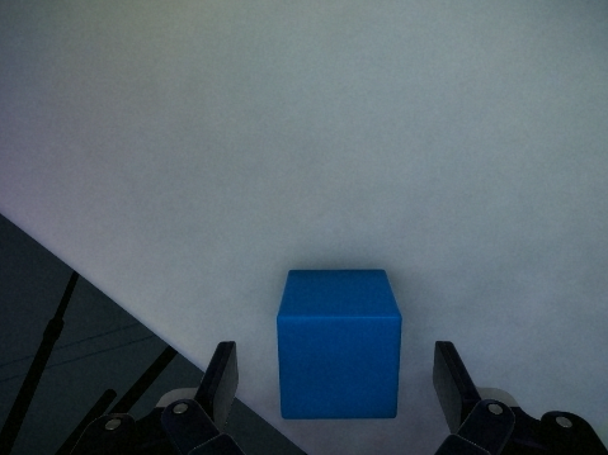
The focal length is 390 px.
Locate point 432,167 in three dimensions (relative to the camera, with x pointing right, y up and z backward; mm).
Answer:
(61, 28, -183)

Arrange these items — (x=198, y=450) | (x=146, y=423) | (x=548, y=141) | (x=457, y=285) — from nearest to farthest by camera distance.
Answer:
1. (x=198, y=450)
2. (x=146, y=423)
3. (x=548, y=141)
4. (x=457, y=285)

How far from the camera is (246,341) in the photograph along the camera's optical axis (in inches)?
8.50

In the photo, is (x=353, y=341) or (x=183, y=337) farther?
(x=183, y=337)

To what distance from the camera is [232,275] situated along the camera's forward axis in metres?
0.205

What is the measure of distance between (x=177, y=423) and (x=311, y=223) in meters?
0.105

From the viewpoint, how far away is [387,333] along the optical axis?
0.505 ft

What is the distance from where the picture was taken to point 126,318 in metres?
1.082

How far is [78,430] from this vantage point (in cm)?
60.6

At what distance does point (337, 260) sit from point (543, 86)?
0.411 ft

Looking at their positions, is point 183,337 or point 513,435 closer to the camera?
point 513,435

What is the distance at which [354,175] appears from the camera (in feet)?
0.612

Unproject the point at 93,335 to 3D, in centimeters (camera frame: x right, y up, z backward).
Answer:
(-56.6, -29.2, -110.3)

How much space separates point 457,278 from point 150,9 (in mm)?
190

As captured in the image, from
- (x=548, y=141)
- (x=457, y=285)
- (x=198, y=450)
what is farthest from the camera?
(x=457, y=285)

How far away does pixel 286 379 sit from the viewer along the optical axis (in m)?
0.163

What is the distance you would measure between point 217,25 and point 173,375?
1.126 meters

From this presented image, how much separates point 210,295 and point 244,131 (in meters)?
0.087

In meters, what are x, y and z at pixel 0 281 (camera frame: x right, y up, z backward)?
(-0.782, -0.142, -1.073)

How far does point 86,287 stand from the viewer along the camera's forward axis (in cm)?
106.2

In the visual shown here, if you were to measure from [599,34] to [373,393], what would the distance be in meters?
0.183

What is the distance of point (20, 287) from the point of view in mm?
1074

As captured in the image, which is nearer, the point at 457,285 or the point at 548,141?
the point at 548,141
